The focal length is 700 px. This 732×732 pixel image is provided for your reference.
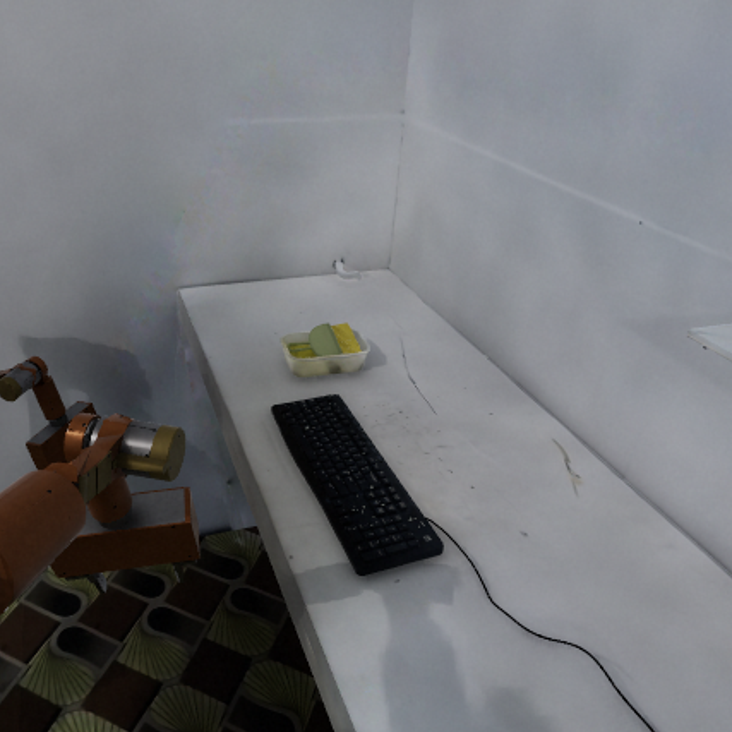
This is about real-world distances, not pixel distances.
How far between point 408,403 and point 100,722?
1120 millimetres

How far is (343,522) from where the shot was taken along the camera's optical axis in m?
1.069

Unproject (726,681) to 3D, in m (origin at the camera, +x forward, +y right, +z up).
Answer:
(0.911, 0.440, -0.388)

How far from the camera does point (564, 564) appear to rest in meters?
1.061

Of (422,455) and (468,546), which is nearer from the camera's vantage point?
(468,546)

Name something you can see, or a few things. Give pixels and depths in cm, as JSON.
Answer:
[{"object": "black keyboard", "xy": [331, 431], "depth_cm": 127.1}, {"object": "pale green hand brush", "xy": [326, 336], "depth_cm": 151.9}]

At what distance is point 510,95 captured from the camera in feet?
4.618

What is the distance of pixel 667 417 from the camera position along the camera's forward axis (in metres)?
1.147

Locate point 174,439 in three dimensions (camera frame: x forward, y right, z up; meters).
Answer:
(0.594, -0.166, -0.064)

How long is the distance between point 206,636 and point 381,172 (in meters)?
1.367

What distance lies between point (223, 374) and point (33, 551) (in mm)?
1045

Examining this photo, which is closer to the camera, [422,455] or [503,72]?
[422,455]

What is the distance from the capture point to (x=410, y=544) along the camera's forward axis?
3.399 ft

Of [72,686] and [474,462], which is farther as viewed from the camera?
[72,686]

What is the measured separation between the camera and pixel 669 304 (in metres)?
1.111

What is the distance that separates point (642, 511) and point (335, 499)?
50.0 centimetres

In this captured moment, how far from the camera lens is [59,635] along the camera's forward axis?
1.891 meters

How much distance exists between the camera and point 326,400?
136.6cm
